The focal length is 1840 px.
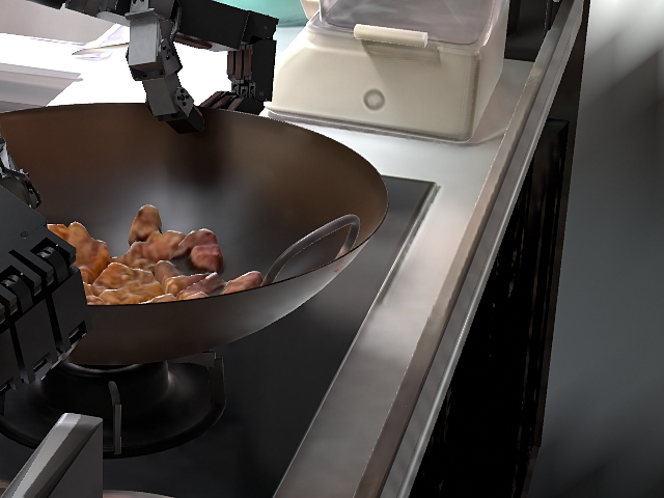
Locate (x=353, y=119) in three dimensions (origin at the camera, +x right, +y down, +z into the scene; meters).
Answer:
(0.026, -0.157, 2.242)

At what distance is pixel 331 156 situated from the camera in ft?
5.396

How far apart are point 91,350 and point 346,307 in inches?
17.86

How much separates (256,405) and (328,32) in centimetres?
72.8

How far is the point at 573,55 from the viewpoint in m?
2.872

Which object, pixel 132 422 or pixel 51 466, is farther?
pixel 132 422

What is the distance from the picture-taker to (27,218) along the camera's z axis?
124.1cm

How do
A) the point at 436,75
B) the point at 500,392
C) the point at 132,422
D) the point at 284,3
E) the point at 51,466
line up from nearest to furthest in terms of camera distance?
the point at 51,466, the point at 132,422, the point at 436,75, the point at 500,392, the point at 284,3

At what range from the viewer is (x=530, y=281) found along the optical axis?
2586 mm

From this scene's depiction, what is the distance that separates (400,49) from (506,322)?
370 millimetres

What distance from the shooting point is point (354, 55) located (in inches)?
87.16

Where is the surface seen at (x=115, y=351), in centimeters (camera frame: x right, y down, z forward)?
(-16.3, 7.7, 138.4)

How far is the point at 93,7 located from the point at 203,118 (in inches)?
5.72

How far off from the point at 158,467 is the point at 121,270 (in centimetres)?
21.2

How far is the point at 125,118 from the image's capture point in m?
1.728

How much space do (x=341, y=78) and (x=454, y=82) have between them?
0.458 feet

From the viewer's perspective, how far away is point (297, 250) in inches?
52.87

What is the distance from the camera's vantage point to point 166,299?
5.223 ft

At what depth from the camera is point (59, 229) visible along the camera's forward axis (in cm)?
165.4

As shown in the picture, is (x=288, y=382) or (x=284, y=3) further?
(x=284, y=3)

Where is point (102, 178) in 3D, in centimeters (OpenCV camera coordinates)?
(-21.3, -6.5, 170.8)

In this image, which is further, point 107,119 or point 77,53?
point 77,53

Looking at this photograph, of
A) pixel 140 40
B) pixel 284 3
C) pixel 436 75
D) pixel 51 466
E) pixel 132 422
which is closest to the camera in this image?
pixel 51 466
